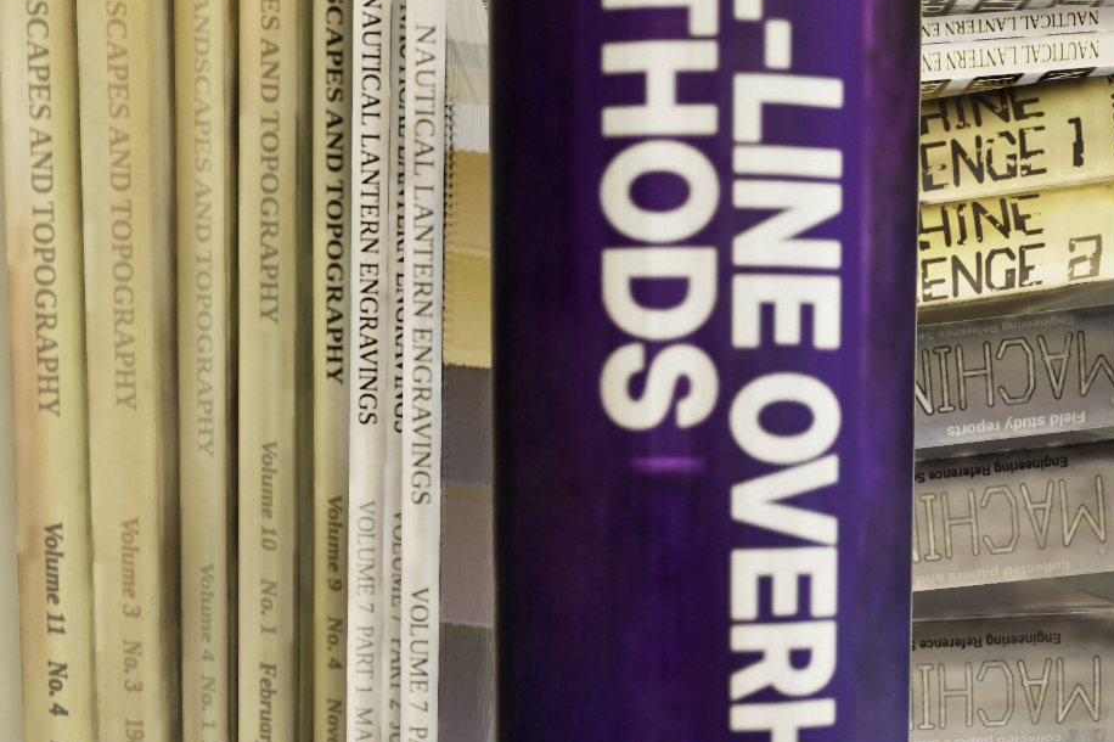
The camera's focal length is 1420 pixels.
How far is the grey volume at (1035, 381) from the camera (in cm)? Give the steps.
True size ≈ 3.6 cm
Opposite edges: (1028, 312), (1042, 434)
Size in the image = √((1042 - 1028)² + (434 - 312)²) = 123 px
Depth = focal length × true size / size in the image = 1420 × 3.6 / 123 = 41.6 cm
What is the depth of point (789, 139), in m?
0.115
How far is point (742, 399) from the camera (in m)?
0.116
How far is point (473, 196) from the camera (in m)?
0.267
